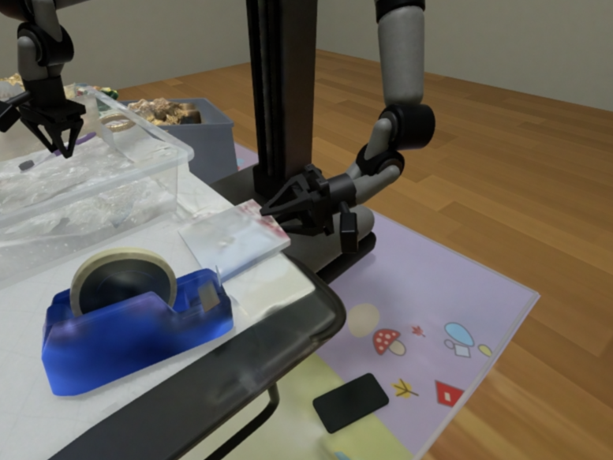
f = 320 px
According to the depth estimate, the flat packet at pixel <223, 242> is 44.5 cm from the camera.
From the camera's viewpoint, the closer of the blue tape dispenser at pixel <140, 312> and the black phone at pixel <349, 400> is the blue tape dispenser.
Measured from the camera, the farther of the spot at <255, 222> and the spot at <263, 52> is the spot at <263, 52>.
